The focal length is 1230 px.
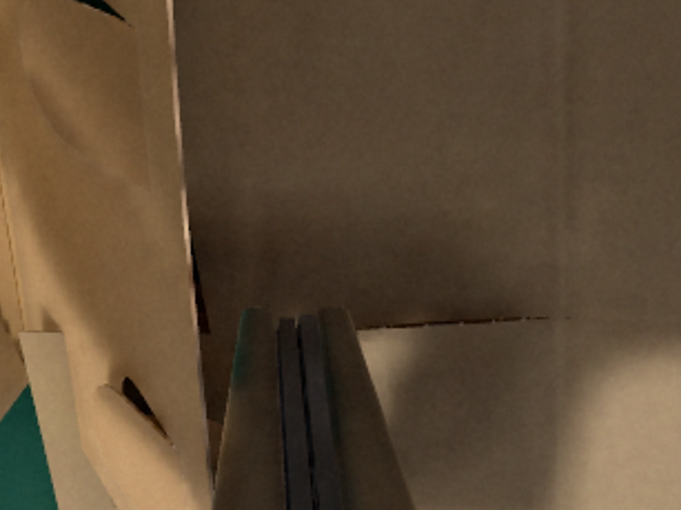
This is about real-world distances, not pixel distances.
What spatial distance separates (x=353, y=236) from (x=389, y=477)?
3.02 inches

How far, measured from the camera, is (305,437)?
4.77 inches

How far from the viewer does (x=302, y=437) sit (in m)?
0.121

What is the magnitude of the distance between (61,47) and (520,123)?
0.067 meters

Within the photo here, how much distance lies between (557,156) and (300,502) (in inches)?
3.31

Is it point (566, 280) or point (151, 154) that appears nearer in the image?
point (151, 154)

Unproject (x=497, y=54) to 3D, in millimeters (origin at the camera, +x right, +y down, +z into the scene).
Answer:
(21, -27, 171)

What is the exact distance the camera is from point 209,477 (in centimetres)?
14.4

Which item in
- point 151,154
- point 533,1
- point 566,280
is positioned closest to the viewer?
point 151,154

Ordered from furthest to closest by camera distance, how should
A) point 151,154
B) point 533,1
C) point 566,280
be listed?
point 566,280, point 533,1, point 151,154

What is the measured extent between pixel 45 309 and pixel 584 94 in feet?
0.316

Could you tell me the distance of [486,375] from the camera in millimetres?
196

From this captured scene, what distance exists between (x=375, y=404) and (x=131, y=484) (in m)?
0.059

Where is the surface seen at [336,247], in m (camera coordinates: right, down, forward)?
(-0.001, -0.001, 0.186)

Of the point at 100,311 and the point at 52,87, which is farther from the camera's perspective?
the point at 100,311

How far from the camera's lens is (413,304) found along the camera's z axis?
19.2cm

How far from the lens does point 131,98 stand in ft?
0.432

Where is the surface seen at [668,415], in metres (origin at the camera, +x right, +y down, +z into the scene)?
(0.051, 0.025, 0.195)

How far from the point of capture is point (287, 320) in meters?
0.149

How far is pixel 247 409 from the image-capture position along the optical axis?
0.124 meters

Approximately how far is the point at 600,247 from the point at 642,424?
32 mm

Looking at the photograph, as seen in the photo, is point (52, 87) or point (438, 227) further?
point (438, 227)

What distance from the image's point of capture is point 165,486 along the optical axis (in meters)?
0.162
